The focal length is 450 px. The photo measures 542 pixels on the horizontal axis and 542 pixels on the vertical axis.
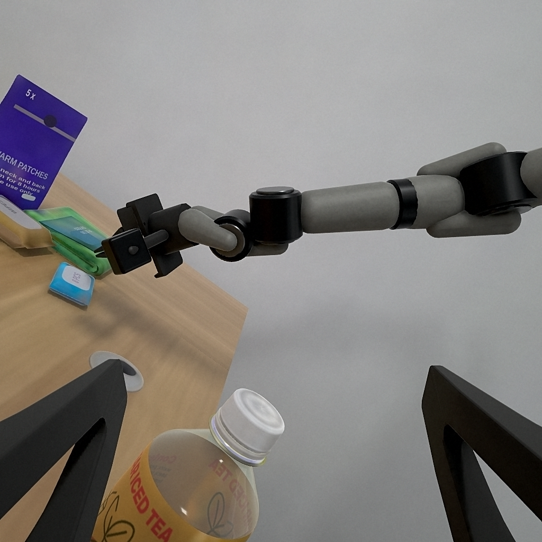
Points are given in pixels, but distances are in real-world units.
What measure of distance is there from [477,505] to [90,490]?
0.272 ft

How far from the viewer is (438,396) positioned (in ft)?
0.350

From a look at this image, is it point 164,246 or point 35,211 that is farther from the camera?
point 35,211

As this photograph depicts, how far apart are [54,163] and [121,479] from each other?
64.9 cm

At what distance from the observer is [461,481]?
0.320 feet

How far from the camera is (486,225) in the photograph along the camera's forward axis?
1.814 ft

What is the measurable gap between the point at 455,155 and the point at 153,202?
39.7 centimetres

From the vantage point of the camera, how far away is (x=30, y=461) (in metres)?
0.074

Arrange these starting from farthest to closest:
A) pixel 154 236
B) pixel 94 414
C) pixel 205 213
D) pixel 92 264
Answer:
pixel 92 264 > pixel 205 213 > pixel 154 236 > pixel 94 414

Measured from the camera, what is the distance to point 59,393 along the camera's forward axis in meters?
0.090

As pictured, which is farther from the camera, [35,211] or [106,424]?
[35,211]

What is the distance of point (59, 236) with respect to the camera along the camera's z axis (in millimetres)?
680

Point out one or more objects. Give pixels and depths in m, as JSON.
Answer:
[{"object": "tan wipes packet", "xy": [12, 232], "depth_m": 0.596}]

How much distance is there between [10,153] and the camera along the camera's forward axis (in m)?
0.677

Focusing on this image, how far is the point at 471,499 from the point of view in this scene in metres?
0.095

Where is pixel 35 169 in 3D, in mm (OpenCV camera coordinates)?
(-372, -160, 707)

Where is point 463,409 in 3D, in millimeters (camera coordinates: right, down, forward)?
(40, 29, 93)

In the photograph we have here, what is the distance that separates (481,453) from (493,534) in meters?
0.020
